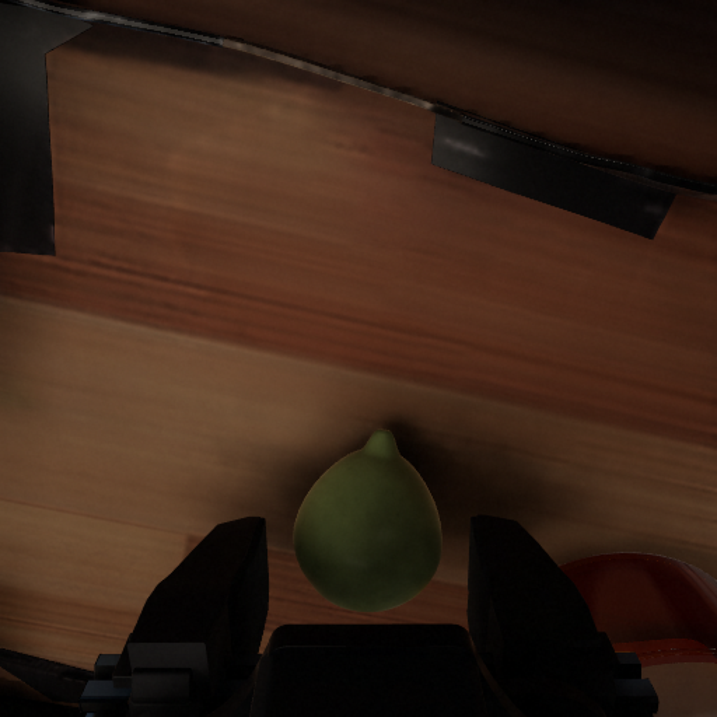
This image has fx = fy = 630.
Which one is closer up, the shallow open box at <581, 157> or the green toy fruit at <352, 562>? the shallow open box
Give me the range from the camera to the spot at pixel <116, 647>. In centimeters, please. 19.1 cm
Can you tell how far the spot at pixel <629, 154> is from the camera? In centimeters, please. 13.4 cm
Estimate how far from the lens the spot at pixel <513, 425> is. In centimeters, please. 16.0 cm
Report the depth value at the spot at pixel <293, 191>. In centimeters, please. 13.8 cm
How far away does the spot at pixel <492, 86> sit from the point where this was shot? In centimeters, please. 12.9 cm
